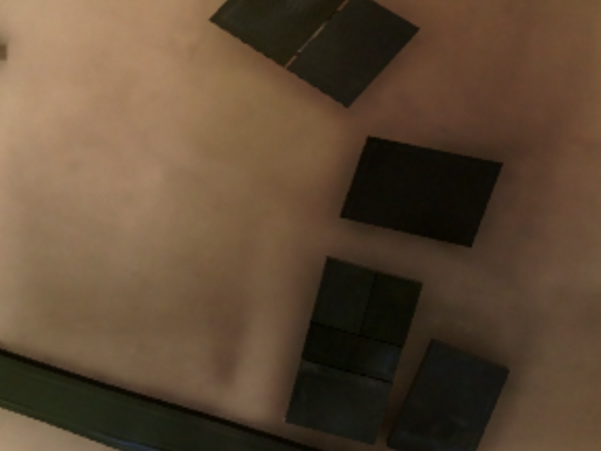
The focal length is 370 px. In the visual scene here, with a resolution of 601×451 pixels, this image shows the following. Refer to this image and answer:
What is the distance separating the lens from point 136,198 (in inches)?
4.26

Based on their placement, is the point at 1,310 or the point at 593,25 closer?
the point at 593,25

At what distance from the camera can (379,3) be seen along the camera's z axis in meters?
0.092

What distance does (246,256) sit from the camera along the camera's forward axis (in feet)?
0.370

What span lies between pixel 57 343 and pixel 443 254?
121 millimetres

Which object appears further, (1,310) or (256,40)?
(1,310)

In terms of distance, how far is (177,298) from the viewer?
11.6 centimetres

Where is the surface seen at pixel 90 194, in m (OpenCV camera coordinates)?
(-0.062, -0.011, 0.108)

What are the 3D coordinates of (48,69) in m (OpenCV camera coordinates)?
(-0.072, -0.045, 0.098)

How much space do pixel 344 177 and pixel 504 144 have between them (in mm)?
47

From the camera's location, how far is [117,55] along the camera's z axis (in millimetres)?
97

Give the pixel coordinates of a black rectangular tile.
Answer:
[385, 34]

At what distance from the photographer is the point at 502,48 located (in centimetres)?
9.5

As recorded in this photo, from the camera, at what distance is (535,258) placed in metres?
0.112

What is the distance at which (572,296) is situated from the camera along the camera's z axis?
11.5 cm

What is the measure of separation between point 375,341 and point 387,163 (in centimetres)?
5.4

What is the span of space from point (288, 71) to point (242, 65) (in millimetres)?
13
